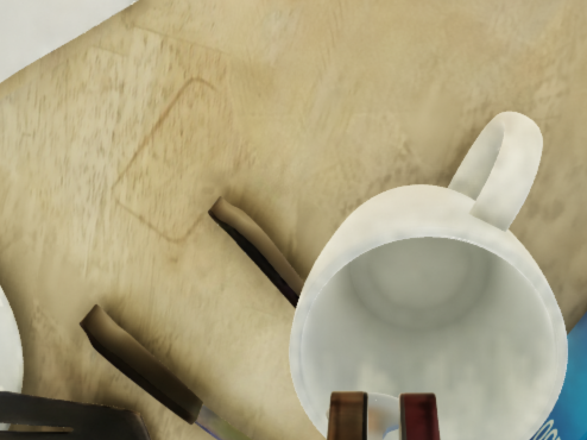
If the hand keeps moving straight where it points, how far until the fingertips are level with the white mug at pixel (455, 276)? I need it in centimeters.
approx. 19.5 cm

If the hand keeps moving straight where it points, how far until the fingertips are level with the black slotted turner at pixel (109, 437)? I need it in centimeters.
approx. 17.5 cm

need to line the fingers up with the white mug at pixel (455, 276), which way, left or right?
right

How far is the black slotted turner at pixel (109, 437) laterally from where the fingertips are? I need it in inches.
left by 5.3 in

